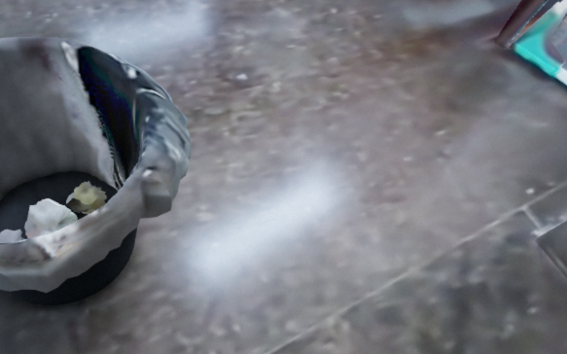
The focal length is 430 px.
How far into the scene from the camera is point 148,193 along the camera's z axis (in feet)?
1.322

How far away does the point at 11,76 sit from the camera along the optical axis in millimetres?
456

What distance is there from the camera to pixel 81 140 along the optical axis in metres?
0.549

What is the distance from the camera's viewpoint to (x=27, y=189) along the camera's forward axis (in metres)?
0.561

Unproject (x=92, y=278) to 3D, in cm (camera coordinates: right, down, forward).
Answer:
(-21.8, 11.6, 49.5)

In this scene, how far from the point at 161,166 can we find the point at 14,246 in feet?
0.436

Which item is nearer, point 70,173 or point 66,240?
point 66,240

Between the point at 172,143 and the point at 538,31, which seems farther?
the point at 538,31

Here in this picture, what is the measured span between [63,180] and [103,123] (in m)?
0.124

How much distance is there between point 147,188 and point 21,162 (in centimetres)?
25.4

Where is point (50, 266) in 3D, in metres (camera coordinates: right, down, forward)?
(-0.188, 0.072, 0.349)

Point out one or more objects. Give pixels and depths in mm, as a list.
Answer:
- crumpled yellow scrap (82, 200): 519 mm

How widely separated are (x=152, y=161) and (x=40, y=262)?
122mm

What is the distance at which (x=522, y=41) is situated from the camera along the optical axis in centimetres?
106.8

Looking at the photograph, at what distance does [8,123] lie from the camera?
0.495m

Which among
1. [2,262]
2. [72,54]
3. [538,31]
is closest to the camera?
[2,262]

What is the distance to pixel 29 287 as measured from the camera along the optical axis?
388mm

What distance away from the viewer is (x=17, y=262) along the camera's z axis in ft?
1.090
